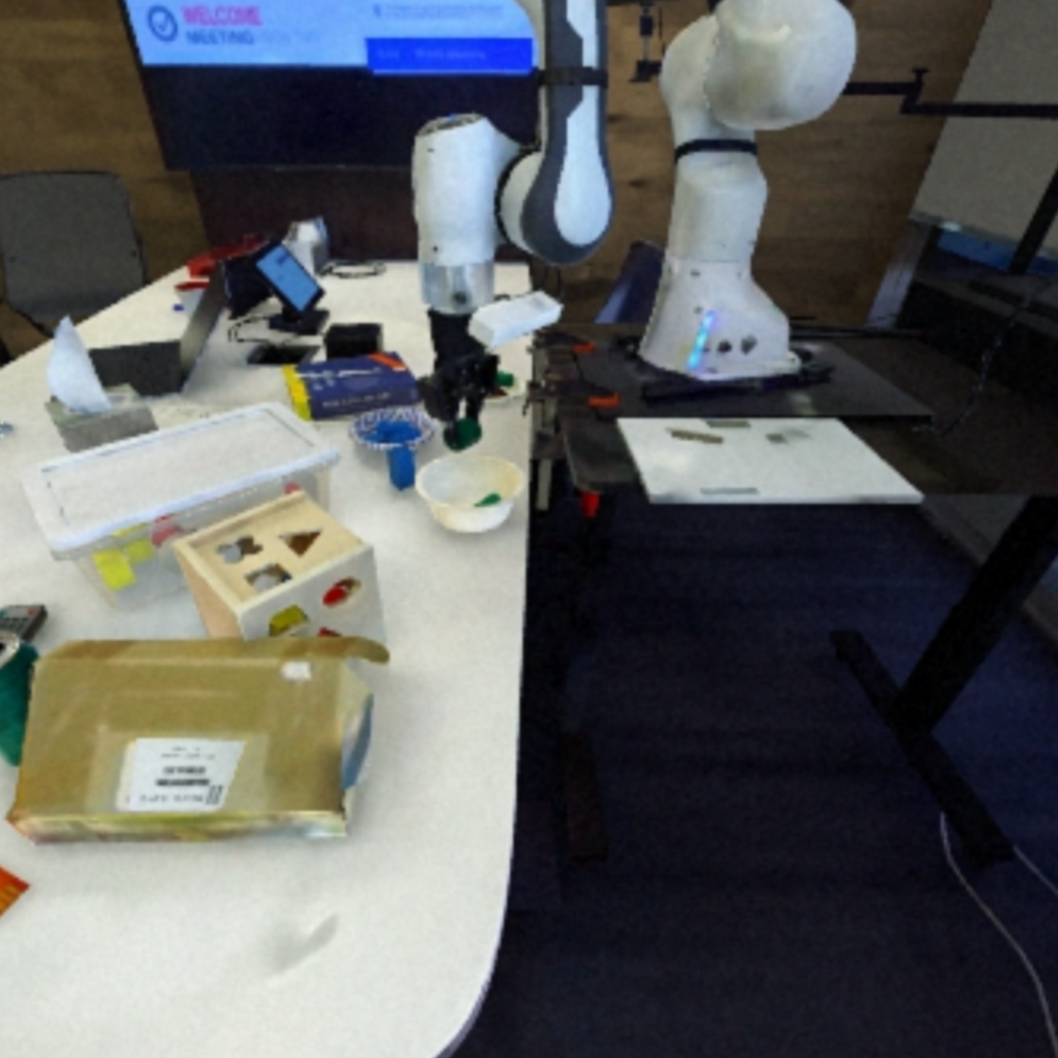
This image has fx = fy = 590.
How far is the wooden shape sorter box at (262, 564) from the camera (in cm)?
54.8
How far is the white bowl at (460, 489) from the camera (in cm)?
83.1
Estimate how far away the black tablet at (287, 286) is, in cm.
148.4
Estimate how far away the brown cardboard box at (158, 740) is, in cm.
46.2
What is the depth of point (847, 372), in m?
0.909
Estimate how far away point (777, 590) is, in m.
1.865
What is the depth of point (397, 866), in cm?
47.2
